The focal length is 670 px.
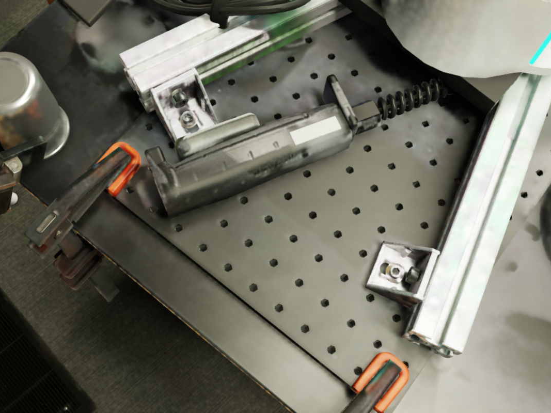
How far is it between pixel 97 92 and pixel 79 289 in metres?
0.942

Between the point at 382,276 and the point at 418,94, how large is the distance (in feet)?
0.500

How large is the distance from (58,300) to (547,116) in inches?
44.79

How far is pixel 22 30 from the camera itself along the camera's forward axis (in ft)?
1.960

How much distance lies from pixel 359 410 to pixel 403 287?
0.104m

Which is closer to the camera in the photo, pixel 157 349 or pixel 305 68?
pixel 305 68

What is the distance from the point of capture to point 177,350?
1.410 metres

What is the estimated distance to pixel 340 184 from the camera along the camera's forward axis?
1.807 ft

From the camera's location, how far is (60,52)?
23.31 inches

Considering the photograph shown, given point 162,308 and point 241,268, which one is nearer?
point 241,268

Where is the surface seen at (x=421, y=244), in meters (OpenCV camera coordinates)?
(0.118, 0.031, 0.537)

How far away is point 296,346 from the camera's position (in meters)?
0.520

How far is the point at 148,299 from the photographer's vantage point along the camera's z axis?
1441 millimetres

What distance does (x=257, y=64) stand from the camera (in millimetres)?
583

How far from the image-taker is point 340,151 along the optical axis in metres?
0.546

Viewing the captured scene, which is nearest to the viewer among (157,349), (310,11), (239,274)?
(239,274)

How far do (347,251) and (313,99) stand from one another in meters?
0.137

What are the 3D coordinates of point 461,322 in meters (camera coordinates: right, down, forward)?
(0.134, 0.083, 0.478)

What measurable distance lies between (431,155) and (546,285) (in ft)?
0.469

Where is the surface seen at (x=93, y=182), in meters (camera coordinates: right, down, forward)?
(-0.138, -0.018, 0.513)

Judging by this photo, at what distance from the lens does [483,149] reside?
523 mm

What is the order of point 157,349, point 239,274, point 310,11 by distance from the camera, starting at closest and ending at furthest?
point 239,274, point 310,11, point 157,349

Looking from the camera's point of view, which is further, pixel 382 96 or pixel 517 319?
pixel 382 96
